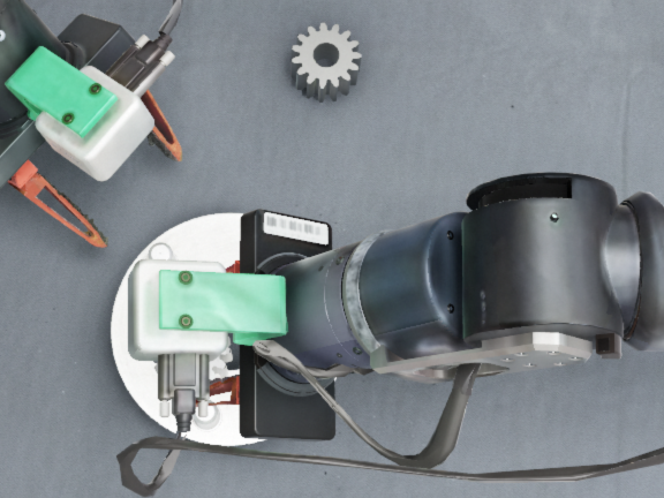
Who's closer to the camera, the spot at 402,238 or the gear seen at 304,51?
the spot at 402,238
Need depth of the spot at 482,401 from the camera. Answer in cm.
76.9 cm
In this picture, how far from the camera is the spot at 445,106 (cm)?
81.2 cm
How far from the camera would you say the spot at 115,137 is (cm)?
62.7 cm
